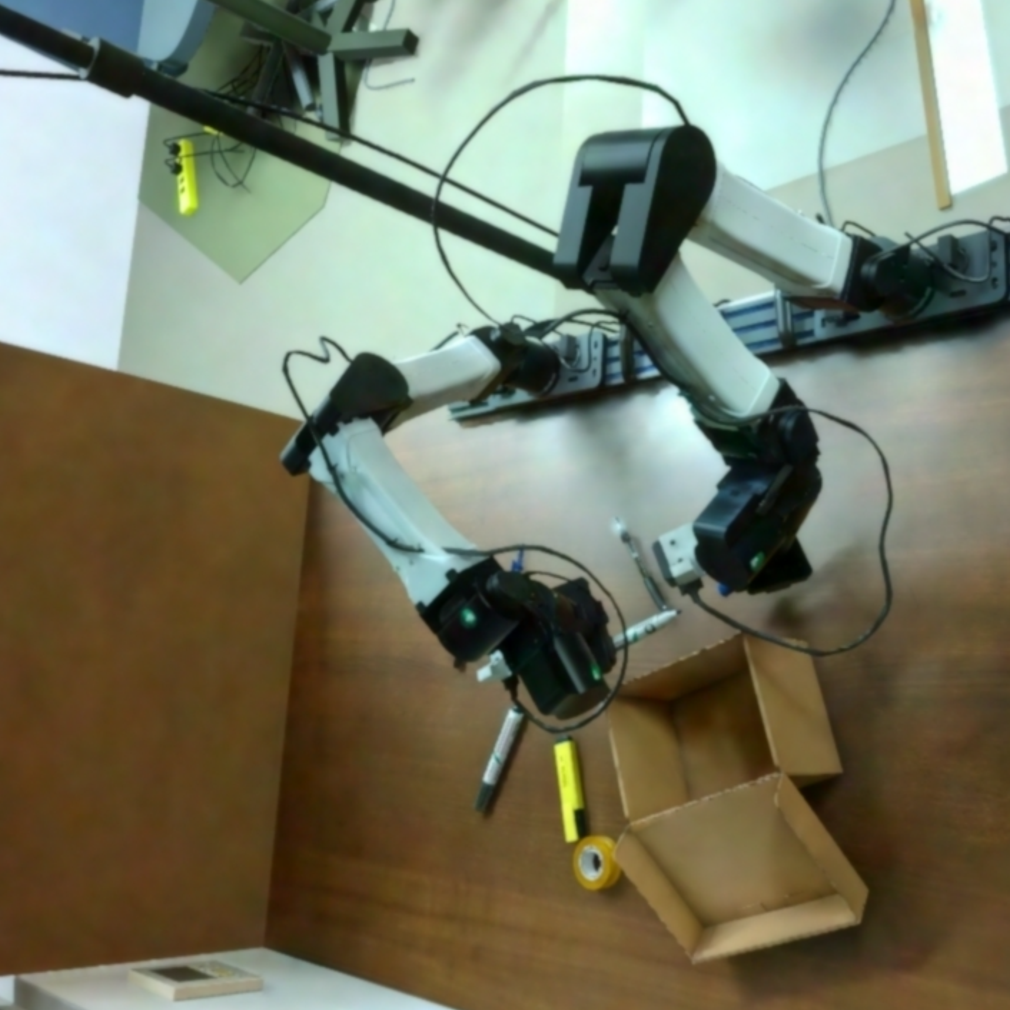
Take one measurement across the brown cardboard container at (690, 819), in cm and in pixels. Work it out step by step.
Real size: about 27.7 cm
Edges: (688, 655), (761, 948)
Size in the image = sqrt((761 - 688)^2 + (948 - 655)^2) = 302 px
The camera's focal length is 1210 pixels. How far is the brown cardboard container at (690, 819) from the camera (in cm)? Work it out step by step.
Distance from the camera = focal length * real size / size in the image = 1210 * 27.7 / 302 = 111.0 cm
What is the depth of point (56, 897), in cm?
154.9
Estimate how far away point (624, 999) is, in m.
1.28
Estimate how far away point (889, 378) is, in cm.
118.5
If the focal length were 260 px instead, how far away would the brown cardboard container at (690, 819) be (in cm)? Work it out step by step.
Distance from the camera = focal length * real size / size in the image = 260 * 27.7 / 302 = 23.8 cm
